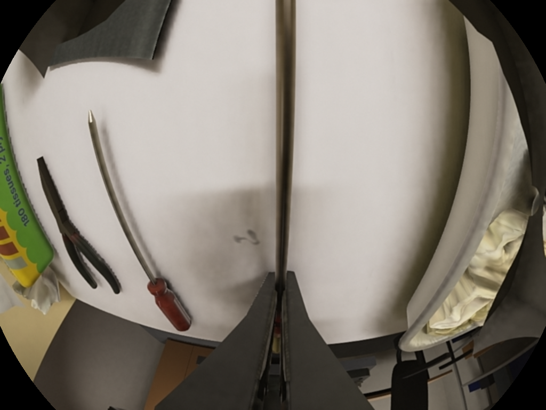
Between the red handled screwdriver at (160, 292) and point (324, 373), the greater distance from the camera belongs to the red handled screwdriver at (160, 292).
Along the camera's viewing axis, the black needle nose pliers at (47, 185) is 7.5 centimetres out.
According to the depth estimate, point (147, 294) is 13.1 centimetres from the camera.
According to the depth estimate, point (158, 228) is 9.0 centimetres from the camera.
